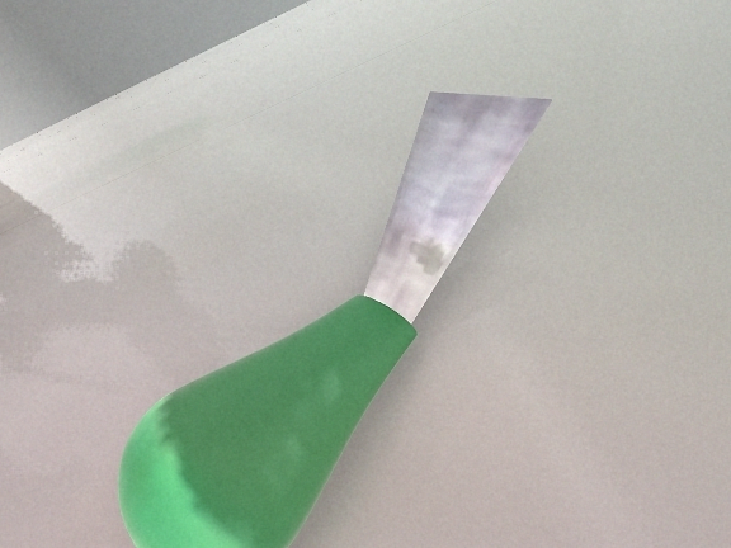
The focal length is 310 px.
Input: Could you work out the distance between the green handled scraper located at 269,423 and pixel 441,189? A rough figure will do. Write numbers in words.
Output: six centimetres
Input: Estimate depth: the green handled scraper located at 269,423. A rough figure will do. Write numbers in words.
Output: five centimetres
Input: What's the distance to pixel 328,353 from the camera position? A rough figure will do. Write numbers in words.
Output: six centimetres
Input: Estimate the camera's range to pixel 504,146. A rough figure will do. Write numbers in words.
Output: seven centimetres
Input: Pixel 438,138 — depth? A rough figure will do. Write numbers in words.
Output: eight centimetres
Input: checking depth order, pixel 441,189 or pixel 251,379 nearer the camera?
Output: pixel 251,379
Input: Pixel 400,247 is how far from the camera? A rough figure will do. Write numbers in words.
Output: eight centimetres
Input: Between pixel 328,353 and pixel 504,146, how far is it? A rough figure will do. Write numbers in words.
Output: six centimetres
